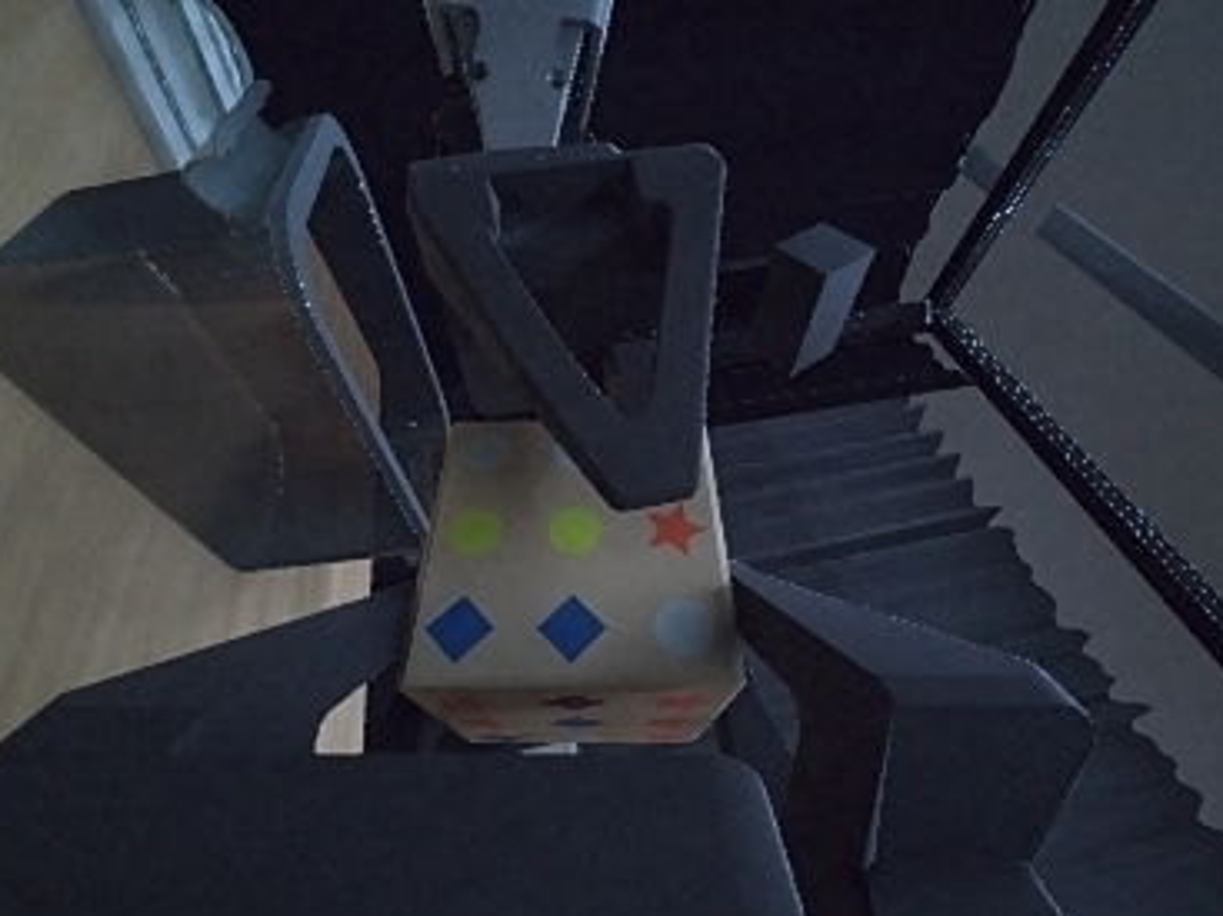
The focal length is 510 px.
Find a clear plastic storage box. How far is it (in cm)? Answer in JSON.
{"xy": [221, 344], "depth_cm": 20.0}
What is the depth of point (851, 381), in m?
1.645
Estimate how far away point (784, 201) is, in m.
1.442
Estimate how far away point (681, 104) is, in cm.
119.3
